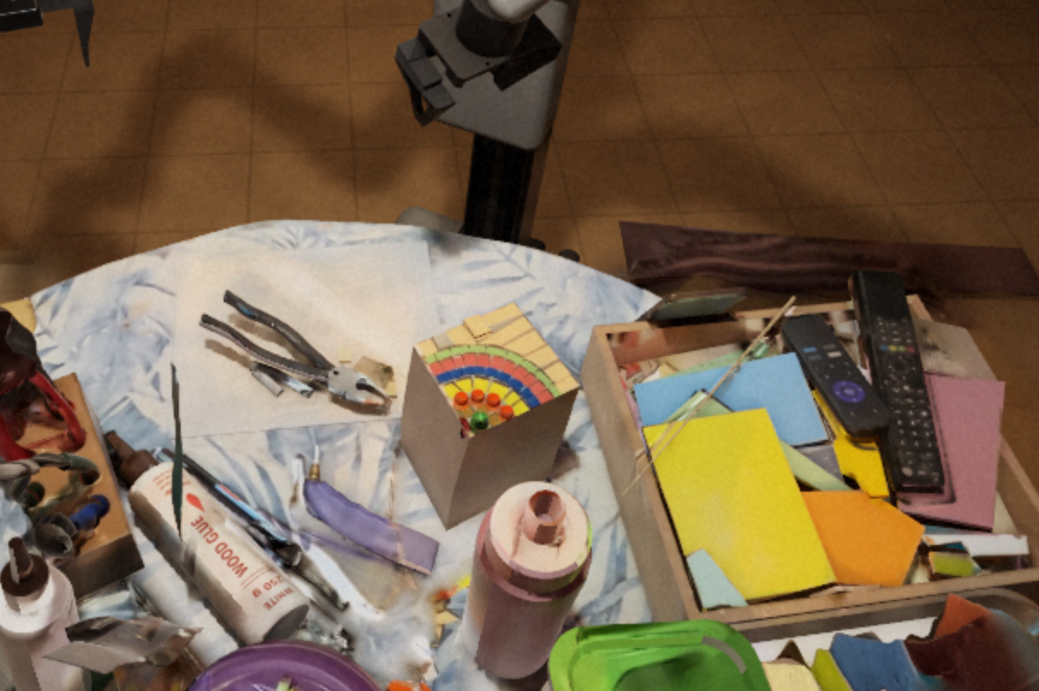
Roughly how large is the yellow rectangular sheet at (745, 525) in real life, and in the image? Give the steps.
True span ≈ 15.8 cm
Opposite edges: (709, 416), (770, 599)
Apparent span = √((770 - 709)² + (599 - 416)²) = 193 px
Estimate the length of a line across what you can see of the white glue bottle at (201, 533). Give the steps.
True span ≈ 5.6 cm
Opposite edges: (175, 558), (225, 512)
Apparent span = √((225 - 175)² + (558 - 512)²) = 68 px
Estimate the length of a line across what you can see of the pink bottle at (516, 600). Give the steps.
True span ≈ 7.3 cm
Opposite edges: (469, 582), (565, 620)
Apparent span = √((565 - 469)² + (620 - 582)²) = 103 px
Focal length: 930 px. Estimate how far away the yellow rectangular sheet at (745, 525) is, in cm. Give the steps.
Distance from the camera = focal length × true span / apparent span = 930 × 15.8 / 193 = 76.1 cm
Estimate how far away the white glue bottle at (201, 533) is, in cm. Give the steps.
Distance from the camera = focal length × true span / apparent span = 930 × 5.6 / 68 = 76.6 cm
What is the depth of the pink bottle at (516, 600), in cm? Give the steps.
Distance from the camera = focal length × true span / apparent span = 930 × 7.3 / 103 = 65.9 cm
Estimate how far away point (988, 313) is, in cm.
198.5
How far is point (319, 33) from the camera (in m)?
2.575
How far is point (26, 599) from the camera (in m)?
0.556
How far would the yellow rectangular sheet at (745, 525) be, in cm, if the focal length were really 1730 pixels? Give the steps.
Distance from the camera = focal length × true span / apparent span = 1730 × 15.8 / 193 = 141.6 cm
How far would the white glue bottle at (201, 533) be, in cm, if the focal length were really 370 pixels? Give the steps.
Distance from the camera = focal length × true span / apparent span = 370 × 5.6 / 68 = 30.5 cm
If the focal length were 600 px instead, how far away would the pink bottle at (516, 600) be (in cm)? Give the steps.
Distance from the camera = focal length × true span / apparent span = 600 × 7.3 / 103 = 42.5 cm
